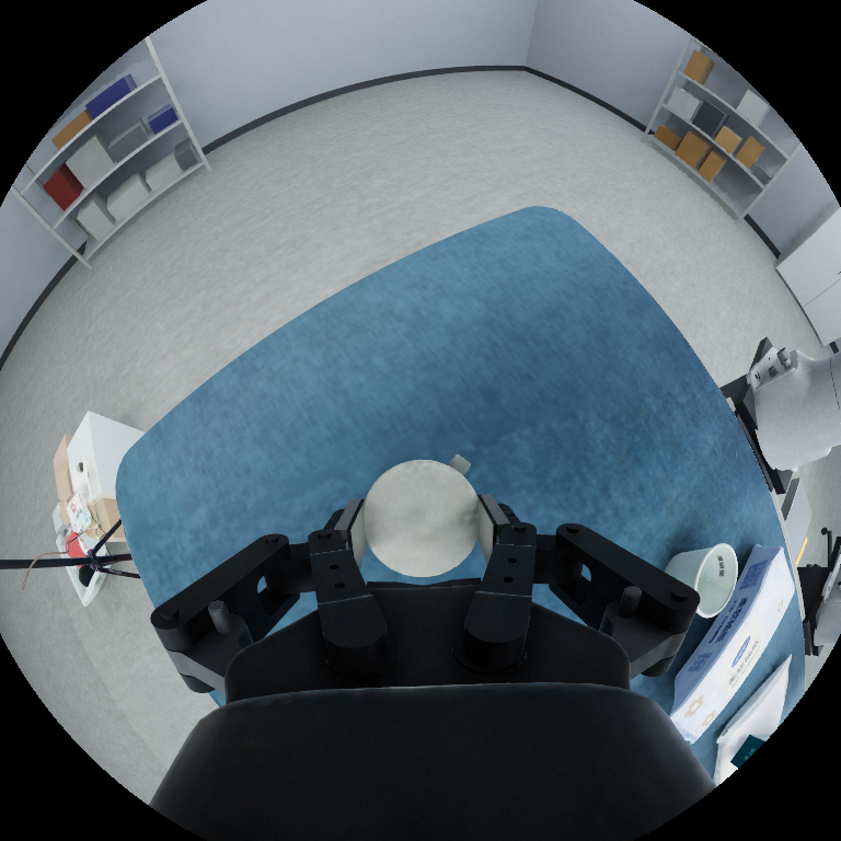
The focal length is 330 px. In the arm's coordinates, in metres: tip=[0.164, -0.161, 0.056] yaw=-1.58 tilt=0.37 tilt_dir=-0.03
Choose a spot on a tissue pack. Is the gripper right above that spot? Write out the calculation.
Tissue pack: pixel (706, 648)
Where the gripper would land: (421, 516)
Error right in the picture ≈ 0.310 m
Error up in the picture ≈ -0.198 m
Picture right, in the arm's axes = (cos(yaw), sin(yaw)) = (cos(-1.58), sin(-1.58)) = (-0.009, -1.000)
Picture up, in the arm's axes = (-sin(yaw), cos(yaw)) = (1.000, -0.009)
Move = error right · picture right + error up · picture up = 0.310 · (-0.009, -1.000) + (-0.198) · (1.000, -0.009) = (-0.201, -0.308) m
Target = tip + move = (0.164, -0.161) + (-0.201, -0.308) = (-0.037, -0.469) m
Length of the move = √((-0.201)² + (-0.308)²) = 0.368 m
Lined up (within 0.02 m)? 0.368 ≥ 0.02, so no
